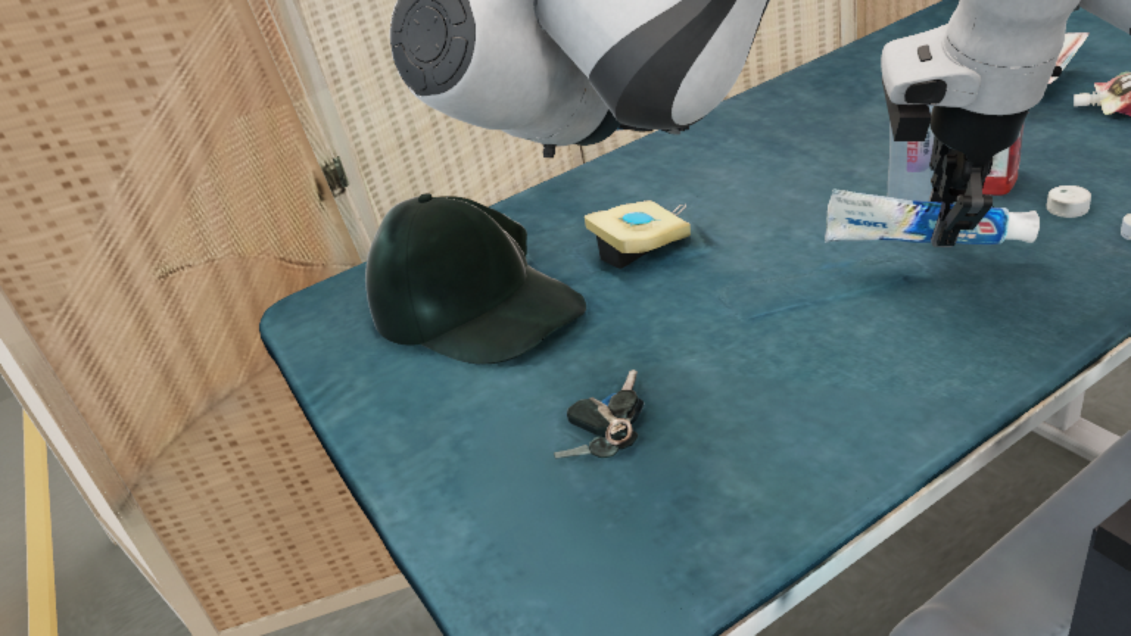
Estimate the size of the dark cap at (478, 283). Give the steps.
Physical size ~ 24.0 cm
Edges: (368, 253), (584, 312)
Size in pixels = sqrt((584 - 368)**2 + (312 - 253)**2) = 224 px
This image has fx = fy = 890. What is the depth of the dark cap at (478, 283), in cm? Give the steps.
Distance from the camera = focal length * physical size / size in pixels = 890 * 24.0 / 224 = 95.4 cm
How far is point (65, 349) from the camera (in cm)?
120.0
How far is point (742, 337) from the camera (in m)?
0.88
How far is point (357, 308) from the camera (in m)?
1.06
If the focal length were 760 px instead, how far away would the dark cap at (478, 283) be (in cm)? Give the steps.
Distance from the camera = focal length * physical size / size in pixels = 760 * 24.0 / 224 = 81.4 cm
